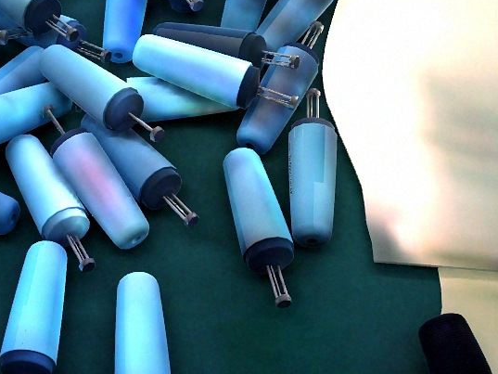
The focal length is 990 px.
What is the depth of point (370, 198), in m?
0.71
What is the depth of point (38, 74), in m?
0.78
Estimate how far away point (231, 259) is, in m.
0.69
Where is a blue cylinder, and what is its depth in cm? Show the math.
Location: (95, 174)
Opposite edges: (72, 188), (110, 161)
Apparent size = √((110 − 72)² + (188 − 161)²) = 47 px
Actual size ≈ 3.3 cm
Depth = focal length × actual size / apparent size = 990 × 3.3 / 47 = 69.5 cm
